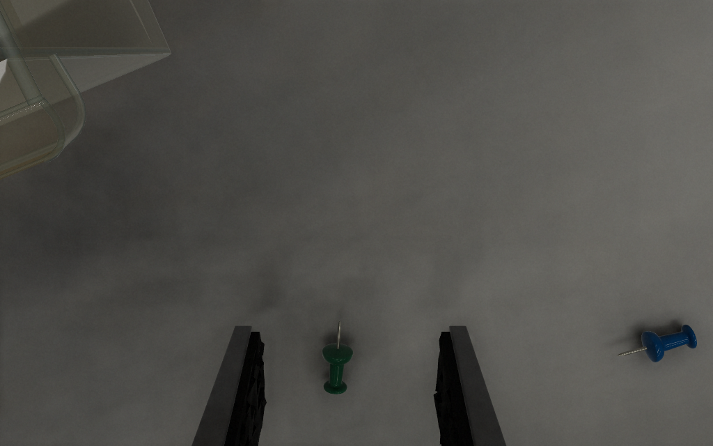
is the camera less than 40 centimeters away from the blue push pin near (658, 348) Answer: yes
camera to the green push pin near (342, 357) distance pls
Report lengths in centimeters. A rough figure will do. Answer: The depth is 19 centimeters.
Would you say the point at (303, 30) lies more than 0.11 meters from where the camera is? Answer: yes
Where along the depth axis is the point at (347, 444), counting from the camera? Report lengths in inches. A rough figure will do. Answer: That's 8 inches.
